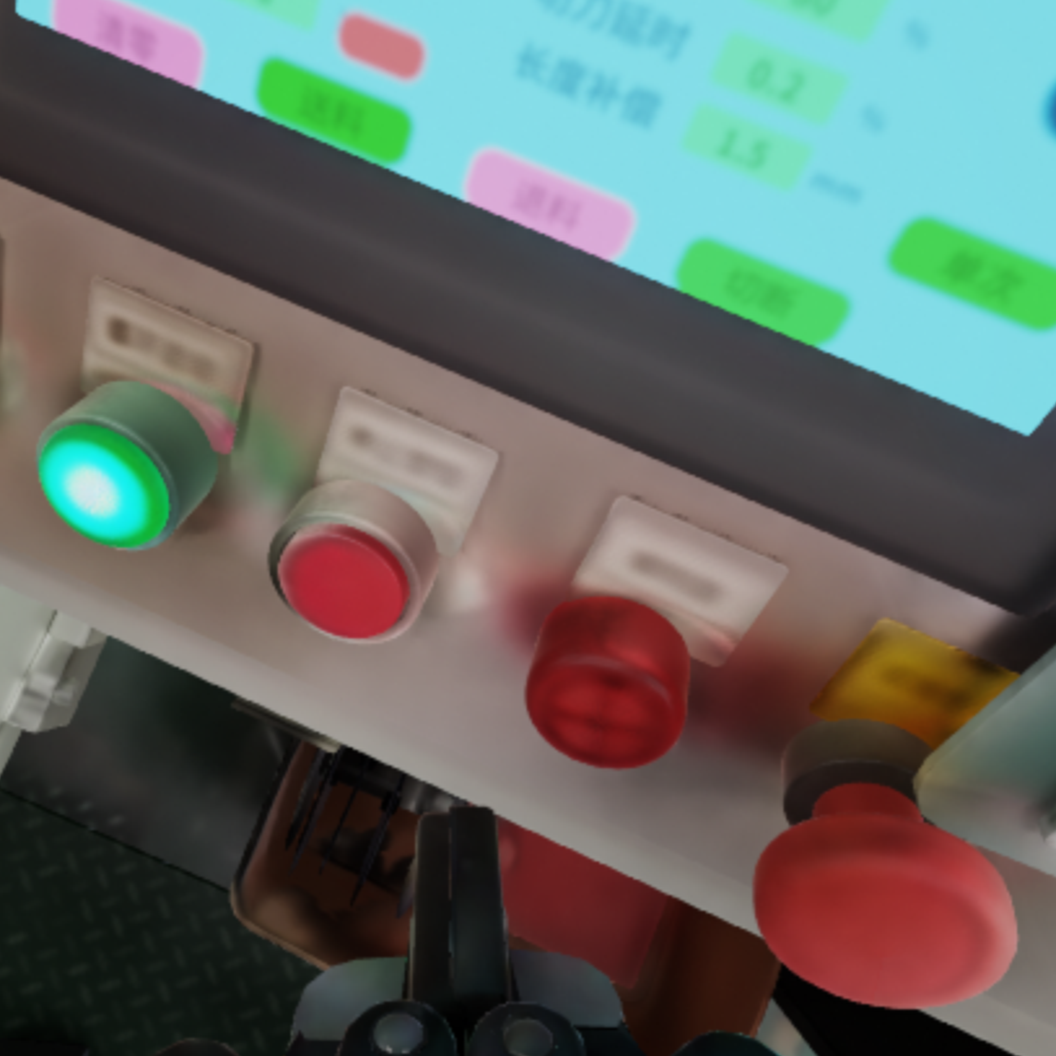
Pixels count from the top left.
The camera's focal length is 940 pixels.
> How far away from the viewer does the green push button @ x=107, y=491 sit?
roughly 0.17 metres
> Please check if the green push button @ x=107, y=491's width goes beyond 0.05 metres.
nope
> Does the plain red button @ x=374, y=585 measure less than 0.01 metres from side to side?
nope
> The red emergency stop @ x=880, y=917 is how far from the camera?
roughly 0.14 metres
